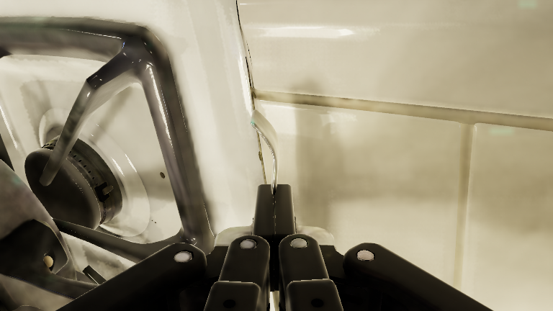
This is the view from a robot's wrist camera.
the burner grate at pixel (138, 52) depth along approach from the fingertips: 40 millimeters
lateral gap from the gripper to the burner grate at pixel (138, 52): 57 millimeters left
